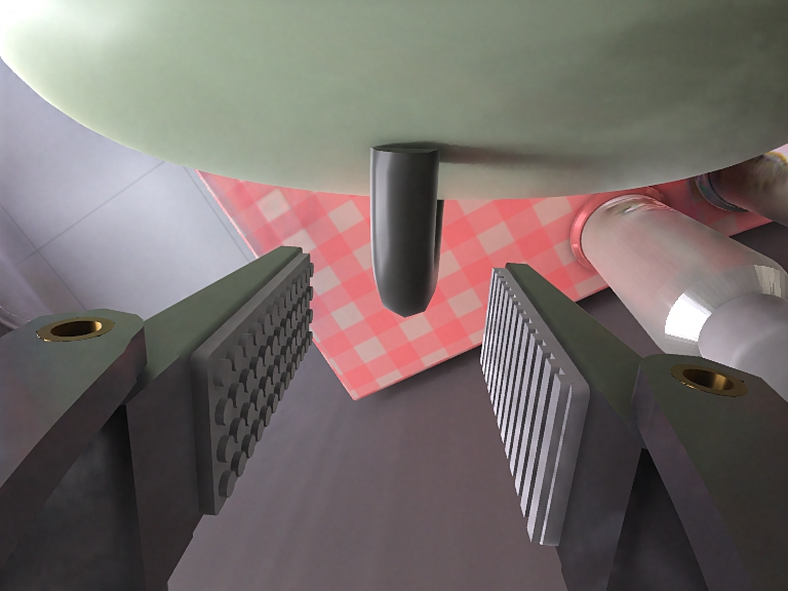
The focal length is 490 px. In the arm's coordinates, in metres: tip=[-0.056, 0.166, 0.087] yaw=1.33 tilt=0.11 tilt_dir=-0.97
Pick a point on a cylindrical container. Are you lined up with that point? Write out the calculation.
Cylindrical container: pixel (651, 274)
Where the gripper would land: (413, 263)
Error right in the image ≈ 0.169 m
Error up in the image ≈ -0.076 m
Image right, in the arm's axes = (cos(yaw), sin(yaw)) = (cos(1.33), sin(1.33)) = (0.238, 0.971)
Image up, in the arm's axes = (-sin(yaw), cos(yaw)) = (-0.971, 0.238)
Move = error right × image right + error up × image up = 0.169 × (0.238, 0.971) + (-0.076) × (-0.971, 0.238) = (0.114, 0.146) m
Goal = tip + move = (-0.056, 0.166) + (0.114, 0.146) = (0.058, 0.312) m
Distance to move = √(0.114² + 0.146²) = 0.185 m
Lined up (within 0.02 m)? 0.185 ≥ 0.02, so no
